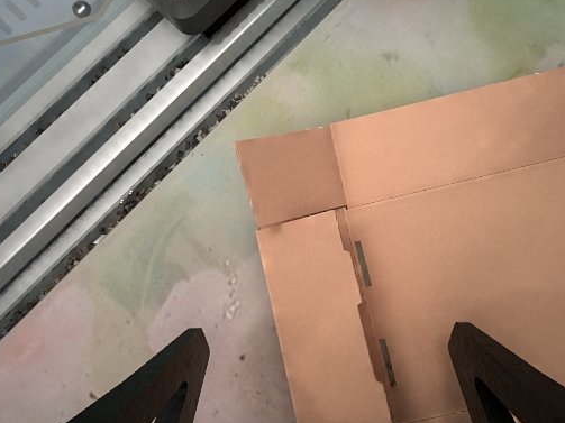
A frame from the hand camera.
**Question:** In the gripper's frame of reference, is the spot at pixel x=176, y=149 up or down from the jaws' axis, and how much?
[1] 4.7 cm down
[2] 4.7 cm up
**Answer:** [2] 4.7 cm up

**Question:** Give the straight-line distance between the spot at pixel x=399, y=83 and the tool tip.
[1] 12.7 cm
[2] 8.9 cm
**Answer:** [1] 12.7 cm

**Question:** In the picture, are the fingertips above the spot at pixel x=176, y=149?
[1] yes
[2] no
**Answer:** [2] no

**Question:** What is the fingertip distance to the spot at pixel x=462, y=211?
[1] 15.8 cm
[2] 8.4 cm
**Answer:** [2] 8.4 cm

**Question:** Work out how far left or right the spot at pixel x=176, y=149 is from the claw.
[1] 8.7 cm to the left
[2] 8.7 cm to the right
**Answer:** [1] 8.7 cm to the left

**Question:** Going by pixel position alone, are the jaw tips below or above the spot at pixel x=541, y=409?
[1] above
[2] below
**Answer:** [1] above

